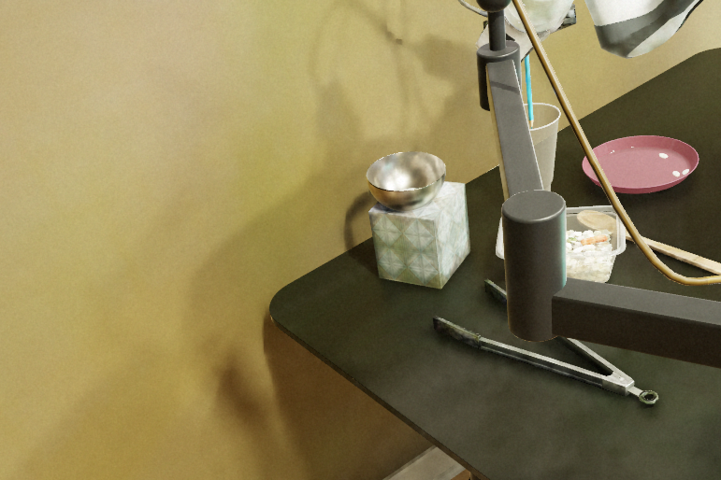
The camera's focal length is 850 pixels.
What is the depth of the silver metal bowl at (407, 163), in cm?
127.5
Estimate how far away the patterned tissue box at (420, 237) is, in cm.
142.6
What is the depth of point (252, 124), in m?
1.29
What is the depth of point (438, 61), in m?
1.43
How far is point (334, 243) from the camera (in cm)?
148.8
